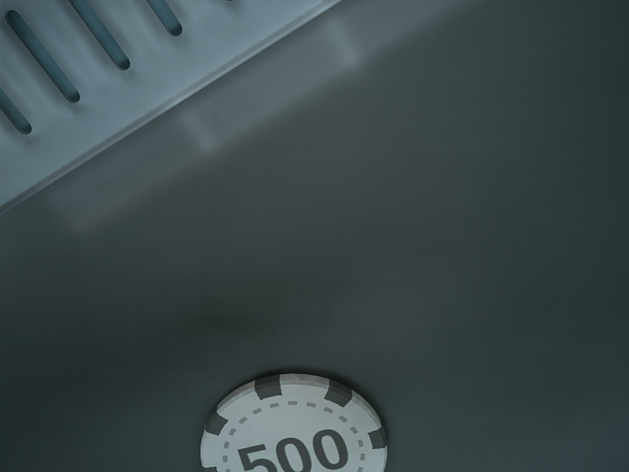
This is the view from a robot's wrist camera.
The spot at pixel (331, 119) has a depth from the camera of 11.9 cm.
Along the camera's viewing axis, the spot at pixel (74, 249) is 12.9 cm out.
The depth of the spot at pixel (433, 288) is 13.4 cm.
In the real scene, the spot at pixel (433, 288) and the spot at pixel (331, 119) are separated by 3.9 cm, point to point.
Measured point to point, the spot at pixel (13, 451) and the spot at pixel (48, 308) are 3.8 cm apart.
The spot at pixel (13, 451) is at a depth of 15.0 cm.
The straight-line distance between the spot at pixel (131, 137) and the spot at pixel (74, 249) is 2.5 cm.
